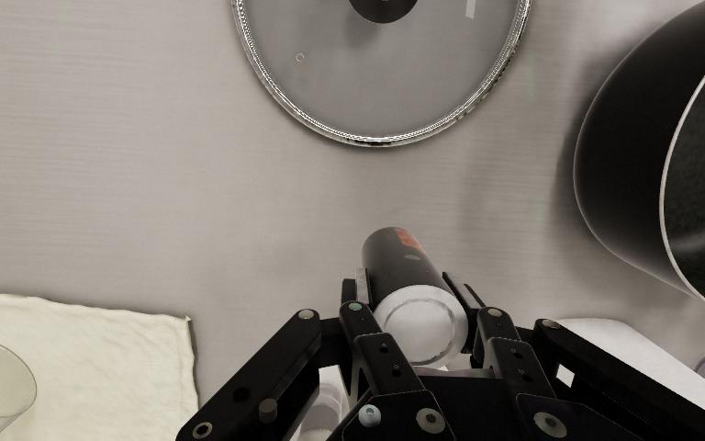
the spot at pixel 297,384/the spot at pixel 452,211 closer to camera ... The spot at pixel 297,384
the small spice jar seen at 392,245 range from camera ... 167 mm
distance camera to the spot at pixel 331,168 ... 293 mm
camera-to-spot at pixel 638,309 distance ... 335 mm
